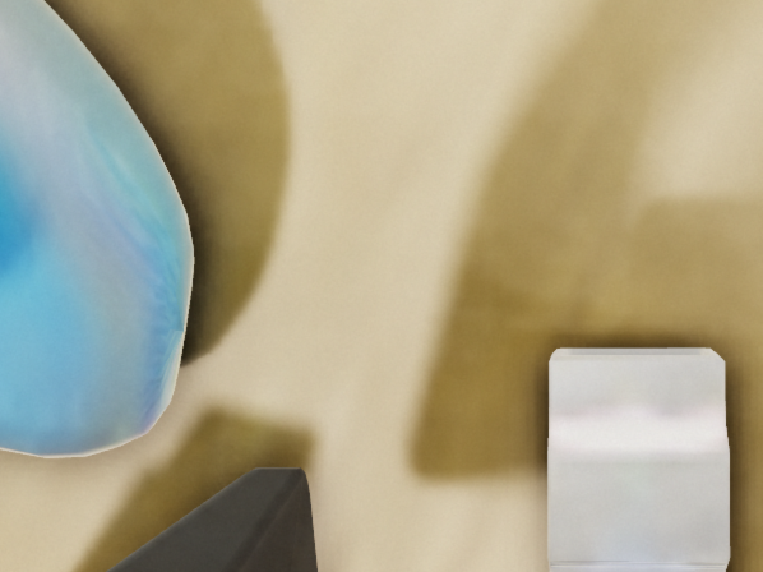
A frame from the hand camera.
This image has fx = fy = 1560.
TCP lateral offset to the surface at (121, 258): 3 centimetres to the left
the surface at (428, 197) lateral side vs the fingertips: left
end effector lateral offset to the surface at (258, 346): 2 centimetres to the left
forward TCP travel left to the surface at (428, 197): 2 centimetres
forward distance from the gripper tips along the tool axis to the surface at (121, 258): 1 centimetre
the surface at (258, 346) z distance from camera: 10 centimetres
